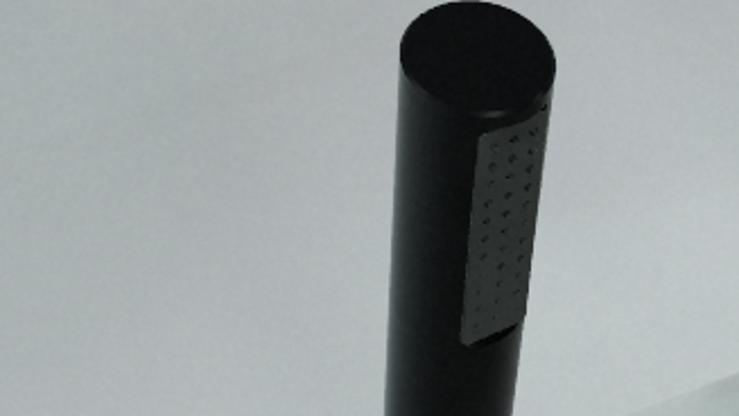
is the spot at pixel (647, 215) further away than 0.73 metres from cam Yes
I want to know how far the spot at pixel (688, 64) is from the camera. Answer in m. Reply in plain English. The depth is 1.62 metres.
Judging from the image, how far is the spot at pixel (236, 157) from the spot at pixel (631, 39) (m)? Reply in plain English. Roughly 0.19 metres in a straight line.
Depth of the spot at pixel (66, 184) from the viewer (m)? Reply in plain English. Maybe 1.56 metres.
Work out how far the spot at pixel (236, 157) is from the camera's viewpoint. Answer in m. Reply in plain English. Looks like 1.57 metres.
